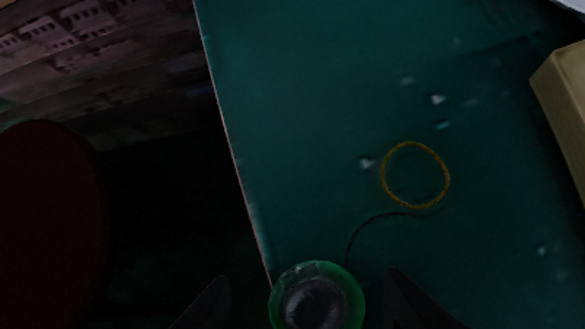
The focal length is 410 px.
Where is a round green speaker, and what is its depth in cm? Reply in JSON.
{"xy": [319, 319], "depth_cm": 10.9}
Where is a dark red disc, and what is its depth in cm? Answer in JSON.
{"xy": [25, 224], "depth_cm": 43.4}
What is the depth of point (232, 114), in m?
0.138
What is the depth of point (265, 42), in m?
0.144
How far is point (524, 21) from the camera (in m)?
0.137
